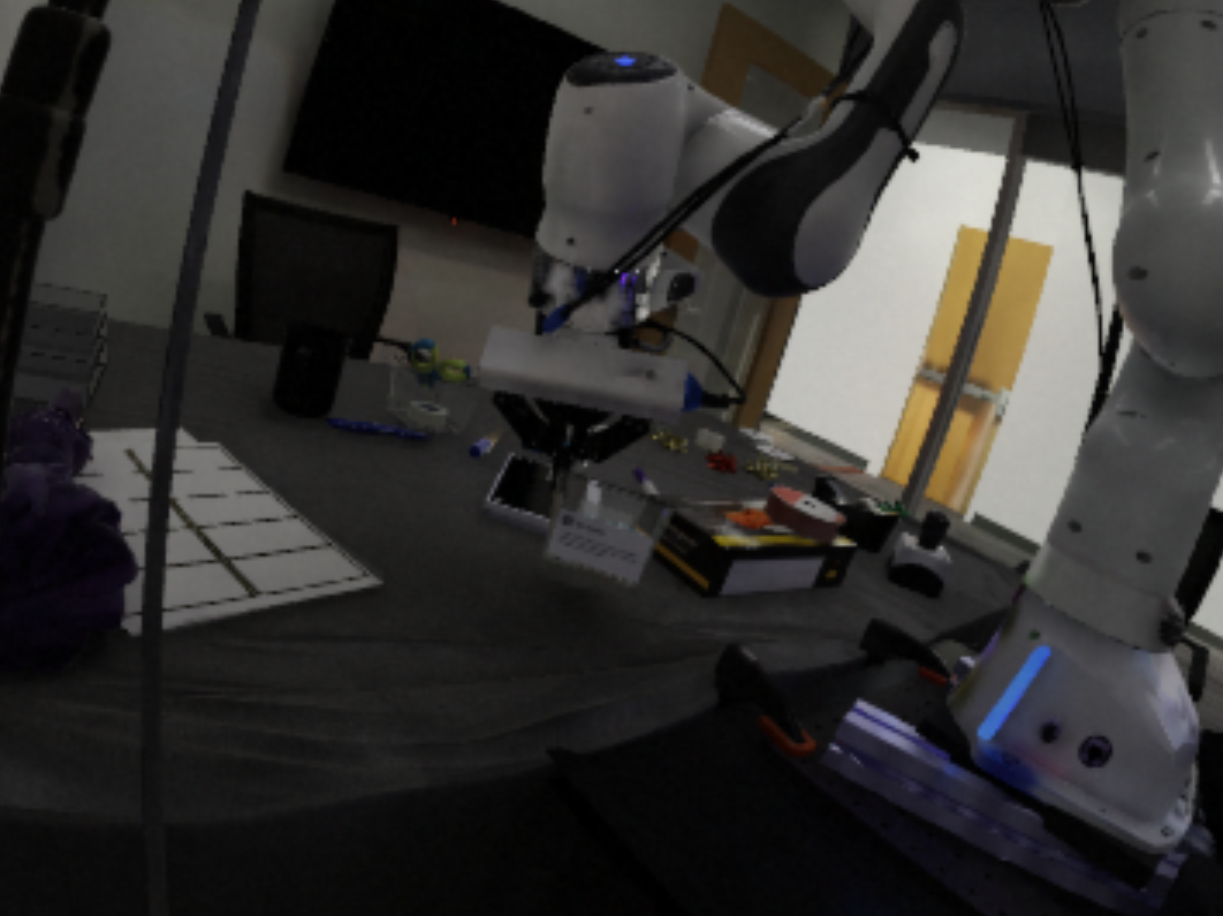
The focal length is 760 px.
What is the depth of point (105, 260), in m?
2.07
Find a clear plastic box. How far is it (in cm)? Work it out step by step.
Pixel: (630, 520)
Endpoints: (549, 511), (656, 547)
Span in the image = √((656 − 549)² + (547 − 511)²) = 113 px
True span ≈ 9.1 cm
Depth = focal length × true span / span in the image = 760 × 9.1 / 113 = 61.2 cm
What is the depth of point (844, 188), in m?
0.42
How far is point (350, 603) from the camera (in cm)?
53.3
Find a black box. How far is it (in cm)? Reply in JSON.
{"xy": [765, 561], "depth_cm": 75.0}
